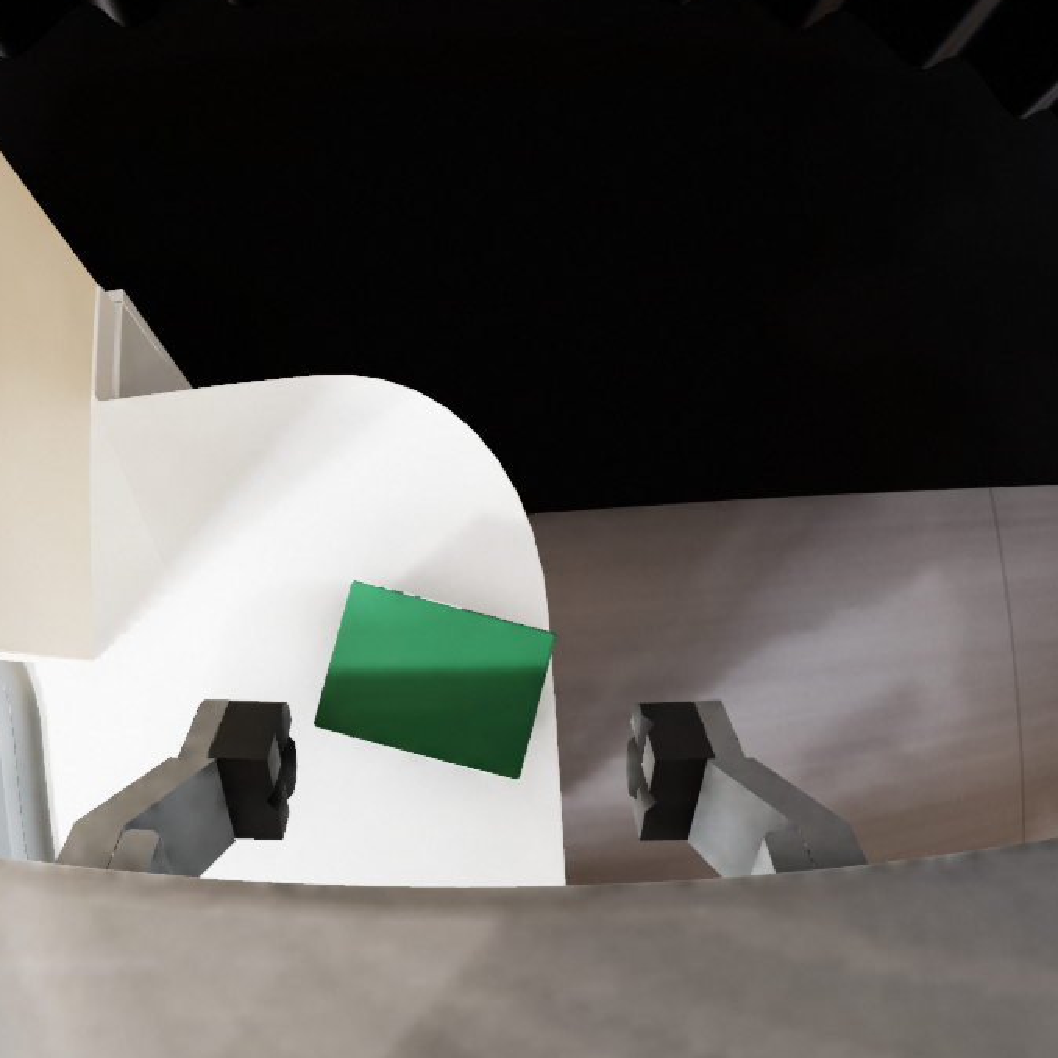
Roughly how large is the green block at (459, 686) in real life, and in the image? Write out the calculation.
Physical size ≈ 3.7 cm
Endpoints: (331, 652), (538, 707)
Size in the image = √((538 - 331)² + (707 - 652)²) = 214 px
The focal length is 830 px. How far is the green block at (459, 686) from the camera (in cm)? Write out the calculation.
Distance = focal length × physical size / size in the image = 830 × 3.7 / 214 = 14.4 cm
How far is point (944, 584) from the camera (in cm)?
77.1
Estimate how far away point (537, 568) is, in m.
0.183
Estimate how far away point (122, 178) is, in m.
0.759
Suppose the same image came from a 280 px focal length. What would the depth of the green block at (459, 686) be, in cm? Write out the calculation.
Distance = focal length × physical size / size in the image = 280 × 3.7 / 214 = 4.8 cm
